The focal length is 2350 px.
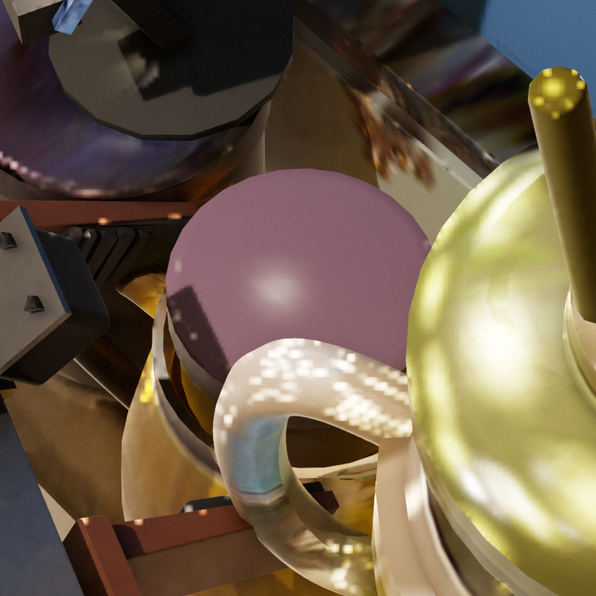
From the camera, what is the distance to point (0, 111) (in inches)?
22.04

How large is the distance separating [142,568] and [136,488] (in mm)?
85

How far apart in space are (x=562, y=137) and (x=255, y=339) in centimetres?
20.1

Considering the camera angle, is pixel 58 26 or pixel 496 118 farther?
pixel 496 118

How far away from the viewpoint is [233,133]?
1.831ft

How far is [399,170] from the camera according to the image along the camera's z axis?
23.54 inches

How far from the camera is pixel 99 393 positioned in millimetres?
645

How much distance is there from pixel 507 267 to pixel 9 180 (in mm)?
192

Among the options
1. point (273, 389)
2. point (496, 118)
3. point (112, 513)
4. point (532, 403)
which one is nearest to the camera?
point (532, 403)

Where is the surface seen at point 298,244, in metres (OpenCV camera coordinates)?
(0.000, -0.012, 0.531)

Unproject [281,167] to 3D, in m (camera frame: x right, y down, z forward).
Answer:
(-0.004, -0.036, 0.655)

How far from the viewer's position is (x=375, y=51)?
0.579 metres

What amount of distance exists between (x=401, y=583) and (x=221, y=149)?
0.513ft

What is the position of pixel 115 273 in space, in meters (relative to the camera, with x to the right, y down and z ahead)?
(-0.043, -0.006, 0.558)

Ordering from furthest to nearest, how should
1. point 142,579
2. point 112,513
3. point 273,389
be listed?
point 112,513
point 142,579
point 273,389

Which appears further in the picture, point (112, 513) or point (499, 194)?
point (112, 513)

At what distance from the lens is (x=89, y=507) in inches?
24.73

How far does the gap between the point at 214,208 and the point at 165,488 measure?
0.071m

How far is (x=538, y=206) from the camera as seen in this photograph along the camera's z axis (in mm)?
402

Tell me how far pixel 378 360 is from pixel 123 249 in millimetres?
71

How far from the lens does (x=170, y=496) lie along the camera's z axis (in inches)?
21.98

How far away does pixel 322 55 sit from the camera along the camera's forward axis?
593mm
